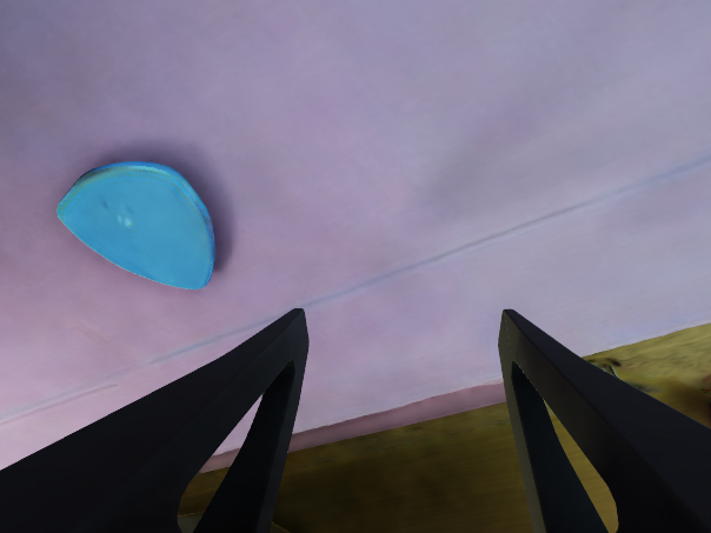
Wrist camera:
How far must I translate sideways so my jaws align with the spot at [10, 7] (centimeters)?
Left 9.4cm

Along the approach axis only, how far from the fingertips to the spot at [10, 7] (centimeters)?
1.9cm

